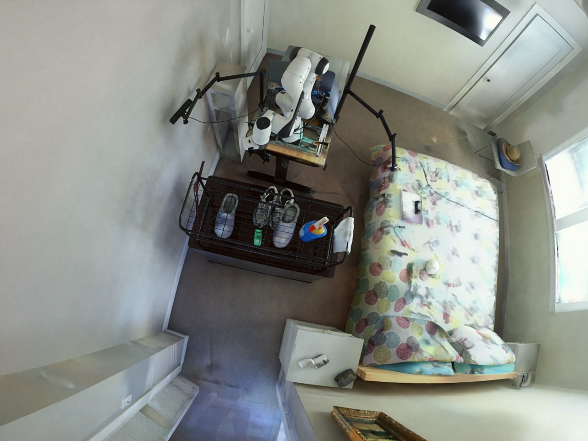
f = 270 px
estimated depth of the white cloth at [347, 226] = 1.26 m
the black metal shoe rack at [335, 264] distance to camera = 1.35 m
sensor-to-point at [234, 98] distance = 1.68 m
